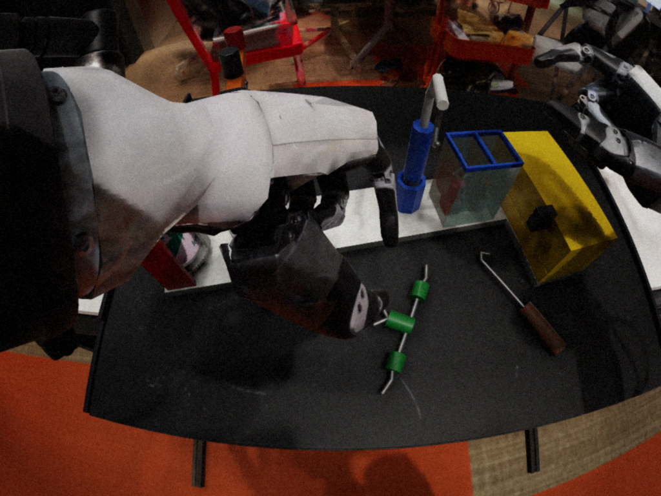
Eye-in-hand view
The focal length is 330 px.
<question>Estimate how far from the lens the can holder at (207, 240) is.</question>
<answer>30.9 centimetres</answer>
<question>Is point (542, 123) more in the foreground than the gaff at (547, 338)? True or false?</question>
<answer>False</answer>
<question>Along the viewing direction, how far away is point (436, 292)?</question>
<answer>30.5 centimetres</answer>
